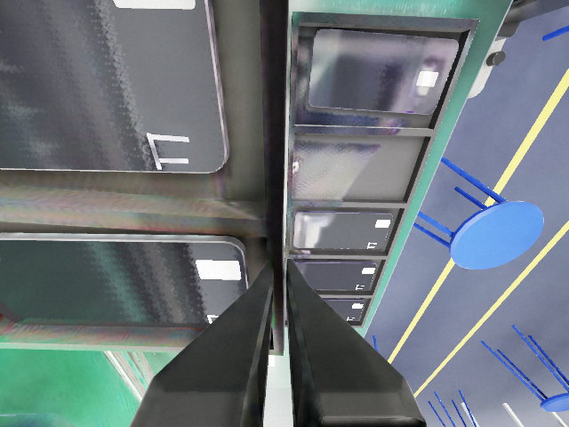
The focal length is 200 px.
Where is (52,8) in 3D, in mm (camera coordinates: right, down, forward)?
(-65, -58, 56)

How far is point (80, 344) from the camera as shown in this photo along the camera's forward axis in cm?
13.2

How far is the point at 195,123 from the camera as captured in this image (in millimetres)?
71

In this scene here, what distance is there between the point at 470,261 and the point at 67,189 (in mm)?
1097

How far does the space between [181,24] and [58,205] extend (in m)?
0.083

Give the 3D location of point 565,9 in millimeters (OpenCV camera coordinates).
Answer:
(1096, -795, 783)

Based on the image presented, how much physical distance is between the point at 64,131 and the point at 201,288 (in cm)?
9.0

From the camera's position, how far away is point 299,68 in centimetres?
23.8

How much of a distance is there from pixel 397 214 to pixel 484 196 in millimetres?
1297

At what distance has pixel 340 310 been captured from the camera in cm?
45.2

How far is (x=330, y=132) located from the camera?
26.2 centimetres

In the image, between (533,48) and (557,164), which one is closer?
(533,48)

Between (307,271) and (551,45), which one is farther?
(551,45)

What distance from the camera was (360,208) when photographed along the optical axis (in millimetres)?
332

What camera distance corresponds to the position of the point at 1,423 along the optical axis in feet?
0.803

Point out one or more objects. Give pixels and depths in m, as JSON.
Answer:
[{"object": "phone", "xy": [383, 76], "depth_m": 0.236}]

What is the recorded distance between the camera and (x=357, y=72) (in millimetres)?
234
